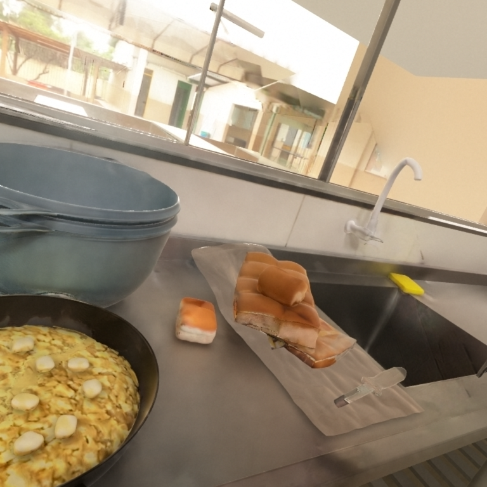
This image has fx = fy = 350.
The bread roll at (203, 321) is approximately 0.069 m in width.
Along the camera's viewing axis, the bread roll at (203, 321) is 0.577 m out.
